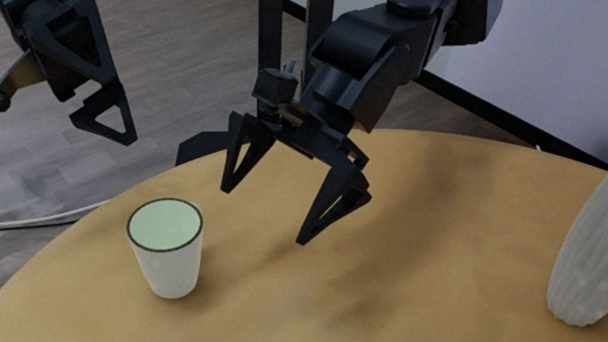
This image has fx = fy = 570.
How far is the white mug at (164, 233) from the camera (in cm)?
62.8
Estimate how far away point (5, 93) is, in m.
0.559
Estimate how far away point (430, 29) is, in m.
0.535
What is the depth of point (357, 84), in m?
0.497
